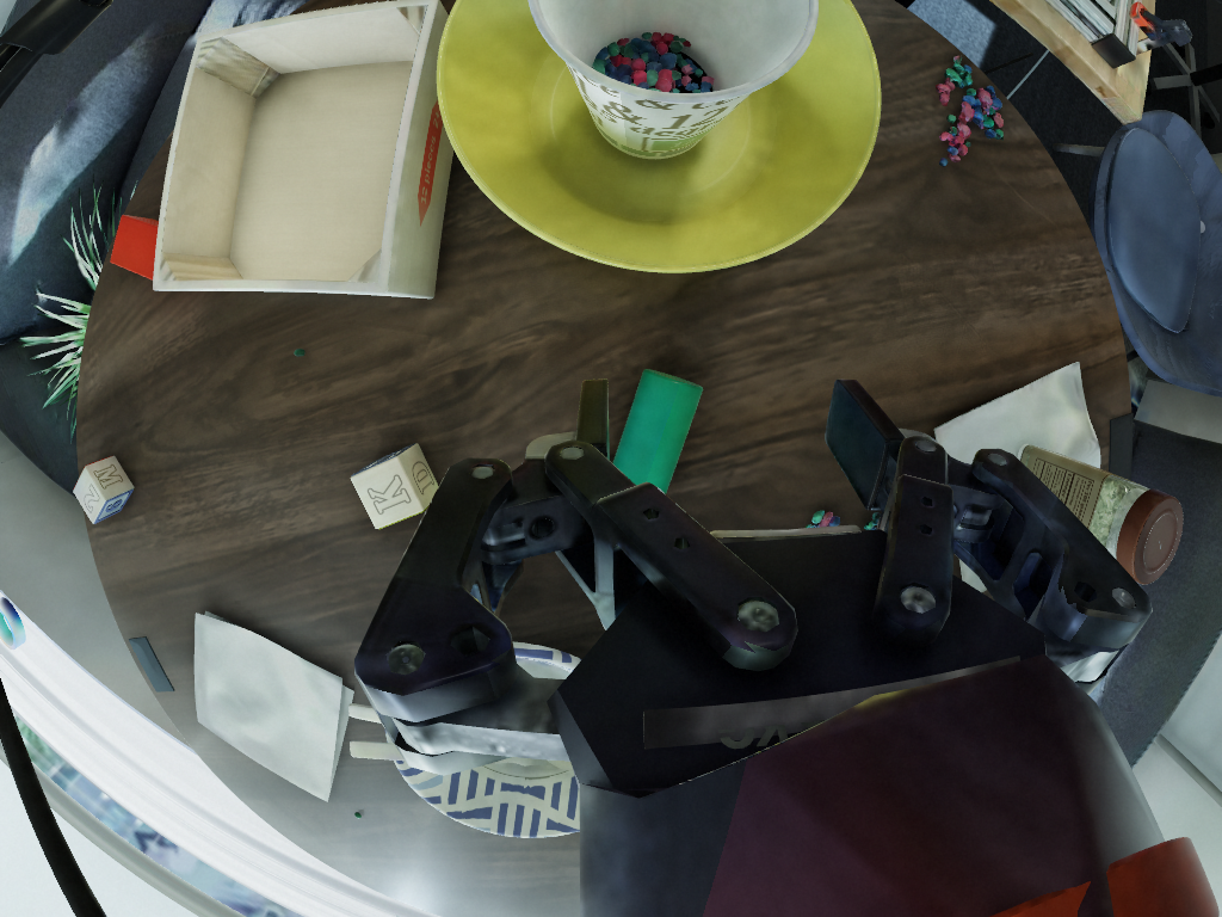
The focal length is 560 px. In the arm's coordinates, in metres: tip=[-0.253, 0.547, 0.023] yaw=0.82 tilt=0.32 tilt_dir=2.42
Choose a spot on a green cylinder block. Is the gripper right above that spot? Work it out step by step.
Green cylinder block: pixel (639, 456)
Spot straight below the gripper: (679, 370)
Gap right in the picture ≈ -0.022 m
Gap up in the picture ≈ -0.035 m
Picture right, in the arm's axes = (cos(yaw), sin(yaw)) = (cos(0.82), sin(0.82)) = (0.682, 0.731)
Picture up, in the arm's axes = (-sin(yaw), cos(yaw)) = (-0.731, 0.682)
Move = gap right × picture right + gap up × picture up = -0.022 × (0.682, 0.731) + (-0.035) × (-0.731, 0.682) = (0.011, -0.040) m
Goal = tip + move = (-0.253, 0.547) + (0.011, -0.040) = (-0.242, 0.507) m
Length of the move = √(0.011² + (-0.040)²) = 0.041 m
Lined up (within 0.02 m)? 0.041 ≥ 0.02, so no
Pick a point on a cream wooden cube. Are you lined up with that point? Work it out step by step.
Cream wooden cube: pixel (412, 478)
Spot straight below the gripper: (679, 370)
Gap right in the picture ≈ -0.128 m
Gap up in the picture ≈ -0.044 m
Picture right, in the arm's axes = (cos(yaw), sin(yaw)) = (cos(0.82), sin(0.82)) = (0.682, 0.731)
Picture up, in the arm's axes = (-sin(yaw), cos(yaw)) = (-0.731, 0.682)
Move = gap right × picture right + gap up × picture up = -0.128 × (0.682, 0.731) + (-0.044) × (-0.731, 0.682) = (-0.055, -0.124) m
Goal = tip + move = (-0.253, 0.547) + (-0.055, -0.124) = (-0.308, 0.423) m
Length of the move = √((-0.055)² + (-0.124)²) = 0.136 m
Lined up (within 0.02 m)? 0.136 ≥ 0.02, so no
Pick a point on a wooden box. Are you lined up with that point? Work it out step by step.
Wooden box: pixel (314, 189)
Spot straight below the gripper: (679, 370)
Gap right in the picture ≈ -0.185 m
Gap up in the picture ≈ 0.105 m
Picture right, in the arm's axes = (cos(yaw), sin(yaw)) = (cos(0.82), sin(0.82)) = (0.682, 0.731)
Picture up, in the arm's axes = (-sin(yaw), cos(yaw)) = (-0.731, 0.682)
Move = gap right × picture right + gap up × picture up = -0.185 × (0.682, 0.731) + 0.105 × (-0.731, 0.682) = (-0.203, -0.064) m
Goal = tip + move = (-0.253, 0.547) + (-0.203, -0.064) = (-0.456, 0.483) m
Length of the move = √((-0.203)² + (-0.064)²) = 0.213 m
Lined up (within 0.02 m)? 0.213 ≥ 0.02, so no
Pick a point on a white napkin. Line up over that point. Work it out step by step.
White napkin: pixel (308, 701)
Spot straight below the gripper: (679, 370)
Gap right in the picture ≈ -0.236 m
Gap up in the picture ≈ -0.201 m
Picture right, in the arm's axes = (cos(yaw), sin(yaw)) = (cos(0.82), sin(0.82)) = (0.682, 0.731)
Picture up, in the arm's axes = (-sin(yaw), cos(yaw)) = (-0.731, 0.682)
Move = gap right × picture right + gap up × picture up = -0.236 × (0.682, 0.731) + (-0.201) × (-0.731, 0.682) = (-0.014, -0.310) m
Goal = tip + move = (-0.253, 0.547) + (-0.014, -0.310) = (-0.267, 0.237) m
Length of the move = √((-0.014)² + (-0.310)²) = 0.310 m
Already lined up (within 0.02 m)? 0.310 ≥ 0.02, so no
